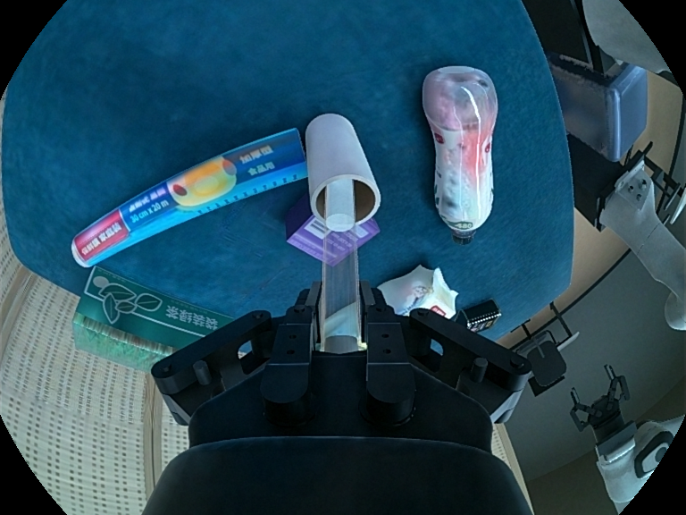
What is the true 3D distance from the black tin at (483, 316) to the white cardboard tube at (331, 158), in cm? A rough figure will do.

53 centimetres.

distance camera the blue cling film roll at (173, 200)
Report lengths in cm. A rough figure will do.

19 centimetres.

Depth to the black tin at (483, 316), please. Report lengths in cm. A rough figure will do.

53 centimetres.

